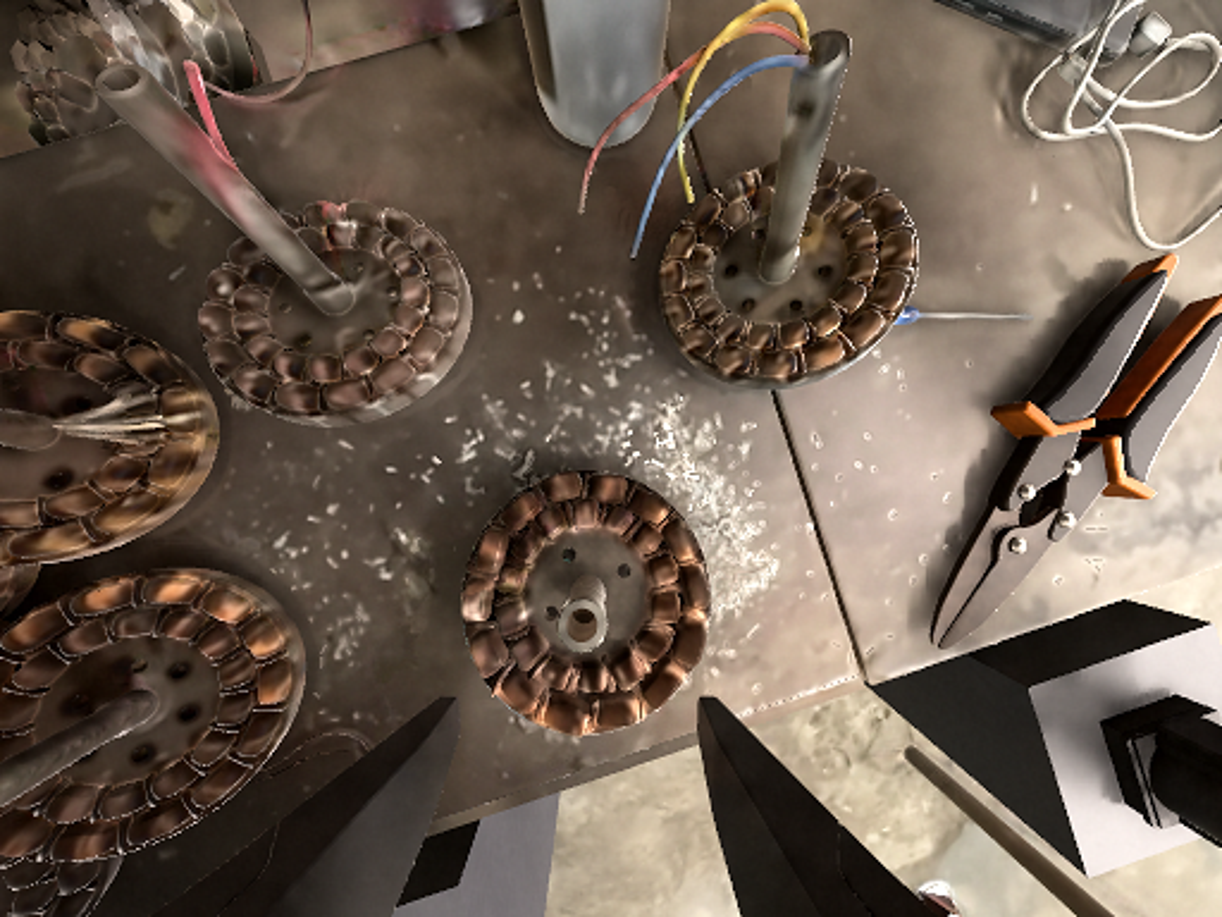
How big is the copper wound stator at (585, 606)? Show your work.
Real size ≈ 13.3 cm
Edge pixels: (585, 471), (585, 734)
Size in pixels = 734 − 471 = 263 px
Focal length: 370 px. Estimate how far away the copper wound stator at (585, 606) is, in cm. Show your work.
Depth = focal length × real size ÷ size in pixels = 370 × 13.3 ÷ 263 = 18.7 cm
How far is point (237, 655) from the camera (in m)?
0.21
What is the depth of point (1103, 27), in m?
0.23
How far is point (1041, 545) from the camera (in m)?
0.24
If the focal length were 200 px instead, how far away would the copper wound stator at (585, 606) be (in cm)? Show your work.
Depth = focal length × real size ÷ size in pixels = 200 × 13.3 ÷ 263 = 10.1 cm
